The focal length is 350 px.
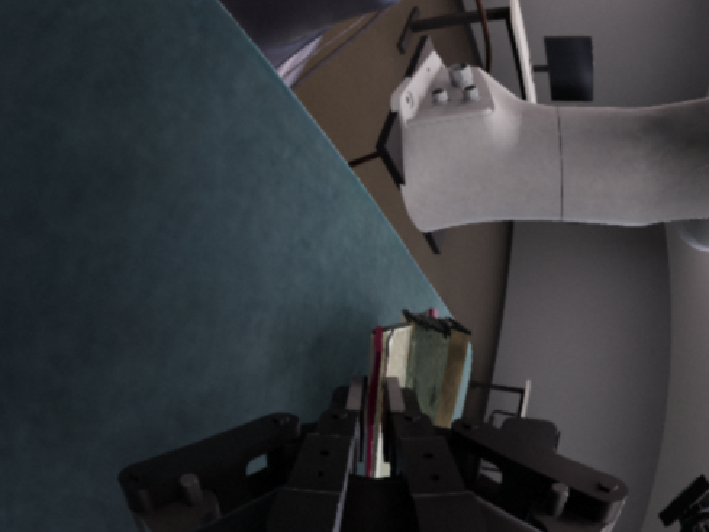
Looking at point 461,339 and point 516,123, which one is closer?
point 461,339

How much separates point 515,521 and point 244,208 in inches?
6.46

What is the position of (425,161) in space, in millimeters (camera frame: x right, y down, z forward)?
(61, -91, 295)

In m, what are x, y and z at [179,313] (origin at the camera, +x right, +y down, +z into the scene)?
(-0.075, 0.019, 0.138)

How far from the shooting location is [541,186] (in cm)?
26.0

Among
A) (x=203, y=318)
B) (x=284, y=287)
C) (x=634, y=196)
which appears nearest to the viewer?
(x=203, y=318)

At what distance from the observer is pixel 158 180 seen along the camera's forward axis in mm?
126

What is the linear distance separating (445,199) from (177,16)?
25.3 cm

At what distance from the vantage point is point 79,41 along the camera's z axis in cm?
8.5

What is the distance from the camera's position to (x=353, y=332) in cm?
25.8

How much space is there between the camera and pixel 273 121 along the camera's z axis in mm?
178

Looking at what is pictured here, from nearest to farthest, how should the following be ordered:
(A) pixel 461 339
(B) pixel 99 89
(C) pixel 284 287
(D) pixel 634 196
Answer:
1. (B) pixel 99 89
2. (A) pixel 461 339
3. (C) pixel 284 287
4. (D) pixel 634 196

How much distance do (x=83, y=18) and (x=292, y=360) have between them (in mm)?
202

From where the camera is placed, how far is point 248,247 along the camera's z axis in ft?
0.562

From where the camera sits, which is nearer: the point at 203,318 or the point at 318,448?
the point at 318,448

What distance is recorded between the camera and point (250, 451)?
8.5cm

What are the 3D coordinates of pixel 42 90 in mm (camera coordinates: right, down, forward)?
(-108, -63, 79)

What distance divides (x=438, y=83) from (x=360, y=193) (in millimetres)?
182

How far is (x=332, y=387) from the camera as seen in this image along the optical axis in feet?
0.781

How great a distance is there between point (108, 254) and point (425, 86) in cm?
33.2

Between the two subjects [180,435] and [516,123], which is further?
[516,123]

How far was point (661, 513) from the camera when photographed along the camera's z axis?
26.7 cm

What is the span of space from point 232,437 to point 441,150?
270 millimetres
